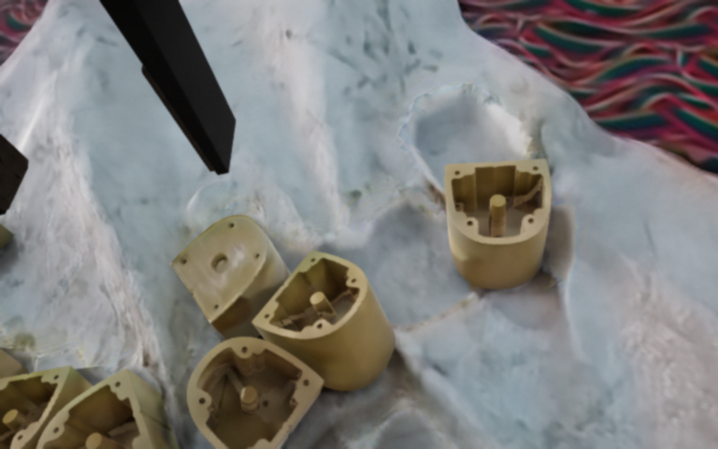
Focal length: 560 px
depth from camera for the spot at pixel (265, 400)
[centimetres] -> 25.8 centimeters
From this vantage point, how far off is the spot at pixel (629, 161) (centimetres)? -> 27.3 centimeters
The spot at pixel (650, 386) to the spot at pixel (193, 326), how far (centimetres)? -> 21.0 centimeters
